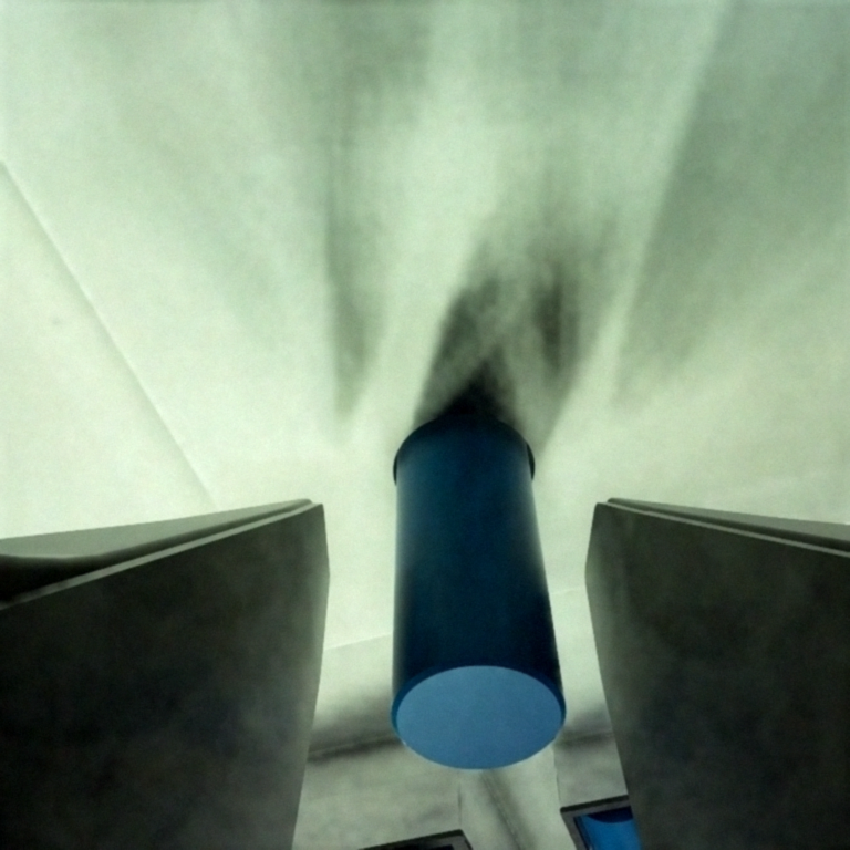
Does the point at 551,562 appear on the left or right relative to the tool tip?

Right.

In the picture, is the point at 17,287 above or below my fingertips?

Above.

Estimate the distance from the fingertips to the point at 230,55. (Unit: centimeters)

About 5.2 cm.

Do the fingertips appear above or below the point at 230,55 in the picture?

Below.

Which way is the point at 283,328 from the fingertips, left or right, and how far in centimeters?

Left 1.9 cm.

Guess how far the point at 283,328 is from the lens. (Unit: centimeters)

About 10.6 cm.

